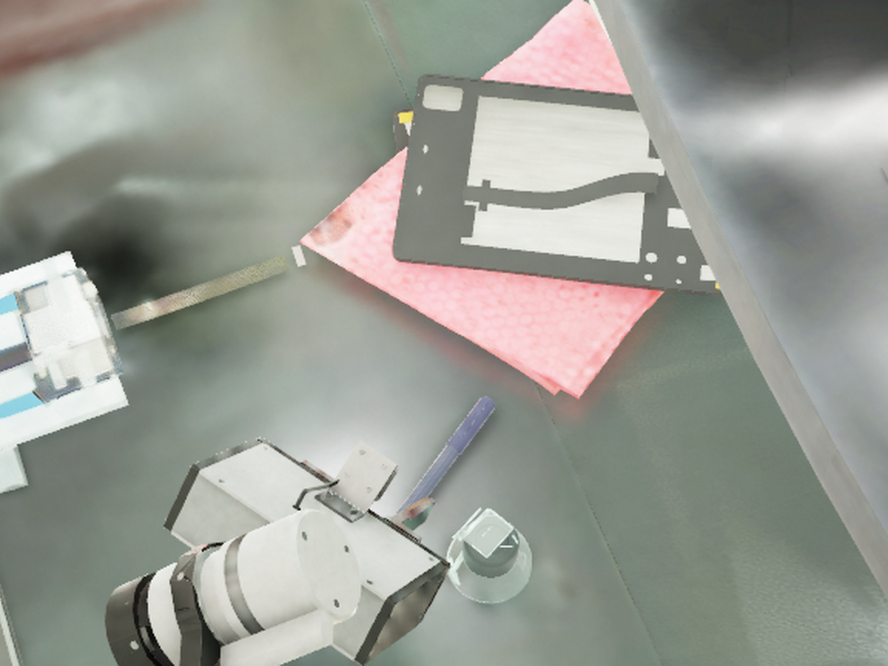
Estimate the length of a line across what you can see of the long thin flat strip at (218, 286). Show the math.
Physical size ≈ 12.9 cm
Endpoints: (114, 322), (286, 263)
Size in pixels = √((286 - 114)² + (322 - 263)²) = 182 px
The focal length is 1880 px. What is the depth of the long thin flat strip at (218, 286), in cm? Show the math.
Distance = focal length × physical size / size in pixels = 1880 × 12.9 / 182 = 133.3 cm
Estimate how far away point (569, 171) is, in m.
1.346
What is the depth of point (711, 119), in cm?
79.3
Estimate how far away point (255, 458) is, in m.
1.099
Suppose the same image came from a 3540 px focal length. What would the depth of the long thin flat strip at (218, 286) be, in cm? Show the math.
Distance = focal length × physical size / size in pixels = 3540 × 12.9 / 182 = 250.9 cm
